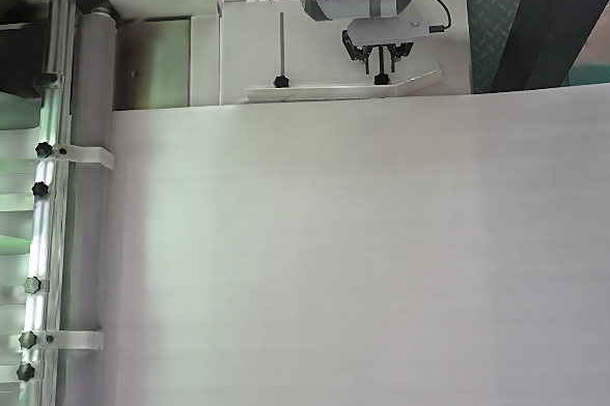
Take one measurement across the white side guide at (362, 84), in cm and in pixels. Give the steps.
True size ≈ 37.5 cm
Endpoints: (243, 89), (435, 82)
Size in pixels = √((435 - 243)² + (89 - 82)²) = 192 px
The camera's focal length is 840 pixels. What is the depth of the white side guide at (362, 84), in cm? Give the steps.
Distance from the camera = focal length × true size / size in pixels = 840 × 37.5 / 192 = 164.1 cm
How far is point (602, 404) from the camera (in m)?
1.432
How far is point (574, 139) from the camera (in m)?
1.568
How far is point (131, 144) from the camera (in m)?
1.679
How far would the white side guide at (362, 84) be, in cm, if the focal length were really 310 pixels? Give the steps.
Distance from the camera = focal length × true size / size in pixels = 310 × 37.5 / 192 = 60.5 cm
